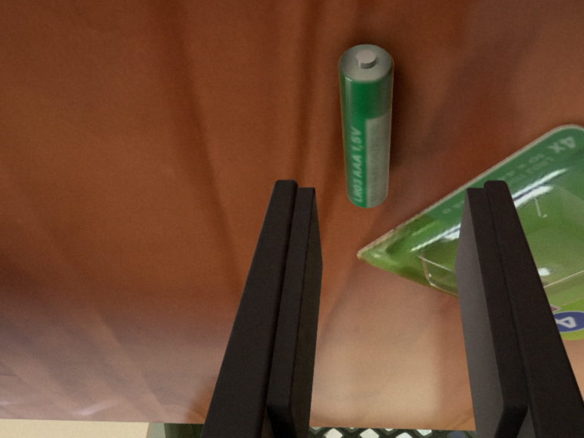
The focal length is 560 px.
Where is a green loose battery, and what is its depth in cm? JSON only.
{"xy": [369, 86], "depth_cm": 10.2}
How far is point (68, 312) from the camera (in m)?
0.22
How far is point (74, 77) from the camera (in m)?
0.11
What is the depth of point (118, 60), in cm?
11.0
